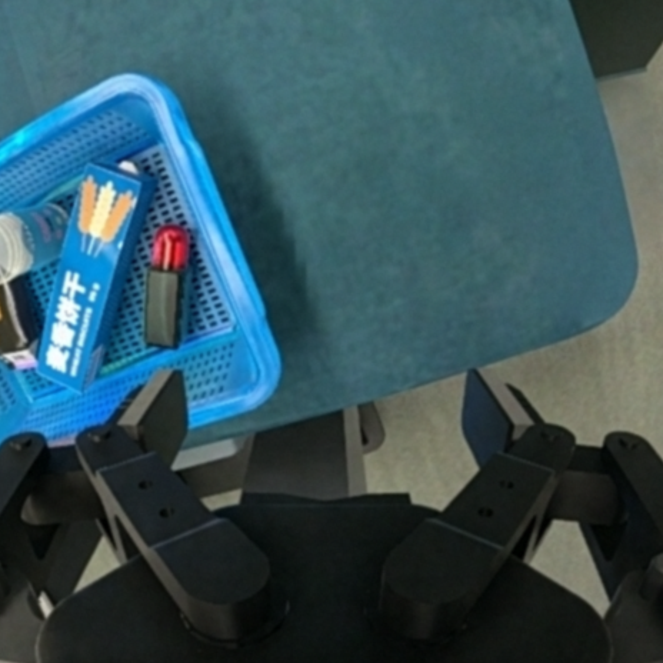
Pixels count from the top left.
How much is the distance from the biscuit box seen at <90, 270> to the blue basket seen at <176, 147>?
5.8 in

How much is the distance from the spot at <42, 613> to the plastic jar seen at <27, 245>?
13.8 in

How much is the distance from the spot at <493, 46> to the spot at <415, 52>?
2.8 in

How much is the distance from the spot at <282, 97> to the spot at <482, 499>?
15.3 in

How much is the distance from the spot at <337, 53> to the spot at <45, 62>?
10.8 in

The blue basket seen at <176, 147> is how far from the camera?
11.9 in

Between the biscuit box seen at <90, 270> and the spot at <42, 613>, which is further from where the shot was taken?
The biscuit box seen at <90, 270>

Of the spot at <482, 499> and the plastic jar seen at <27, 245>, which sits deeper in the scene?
The plastic jar seen at <27, 245>

